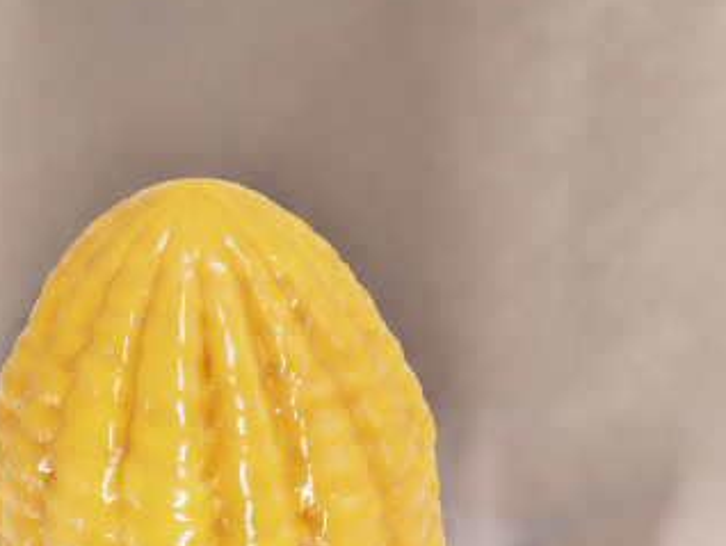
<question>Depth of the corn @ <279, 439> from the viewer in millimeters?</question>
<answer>127</answer>
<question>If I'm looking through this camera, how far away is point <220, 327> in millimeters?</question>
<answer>125</answer>
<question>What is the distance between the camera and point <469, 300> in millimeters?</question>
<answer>164</answer>
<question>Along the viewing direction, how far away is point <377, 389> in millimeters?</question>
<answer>134</answer>
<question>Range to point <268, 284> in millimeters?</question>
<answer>128</answer>
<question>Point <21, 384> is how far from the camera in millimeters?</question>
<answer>135</answer>
